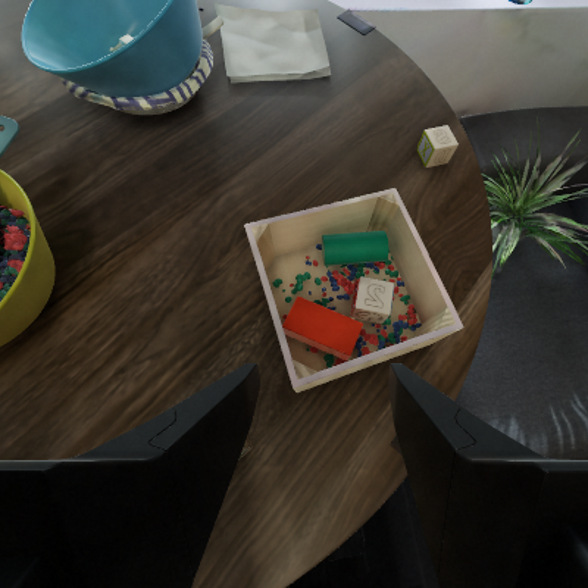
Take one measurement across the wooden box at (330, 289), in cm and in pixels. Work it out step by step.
True size: about 13.2 cm
Endpoints: (269, 308), (431, 260)
Size in pixels = sqrt((431 - 269)^2 + (308 - 260)^2) = 169 px
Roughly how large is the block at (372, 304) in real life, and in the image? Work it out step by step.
True size: about 3.6 cm
Endpoints: (369, 320), (377, 279)
Size in pixels = sqrt((377 - 369)^2 + (320 - 279)^2) = 42 px
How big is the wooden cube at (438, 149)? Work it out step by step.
True size: about 4.2 cm
Endpoints: (428, 129), (445, 163)
Size in pixels = sqrt((445 - 428)^2 + (163 - 129)^2) = 38 px
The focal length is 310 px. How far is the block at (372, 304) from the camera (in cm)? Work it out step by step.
Depth = focal length * true size / size in pixels = 310 * 3.6 / 42 = 26.6 cm
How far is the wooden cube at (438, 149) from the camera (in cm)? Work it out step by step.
Depth = focal length * true size / size in pixels = 310 * 4.2 / 38 = 34.3 cm
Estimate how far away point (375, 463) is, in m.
0.254
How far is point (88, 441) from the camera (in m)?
0.241
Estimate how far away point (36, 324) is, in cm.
26.6
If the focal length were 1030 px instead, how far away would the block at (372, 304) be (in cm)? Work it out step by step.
Depth = focal length * true size / size in pixels = 1030 * 3.6 / 42 = 88.3 cm
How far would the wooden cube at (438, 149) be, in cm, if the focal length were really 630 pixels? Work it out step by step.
Depth = focal length * true size / size in pixels = 630 * 4.2 / 38 = 69.6 cm
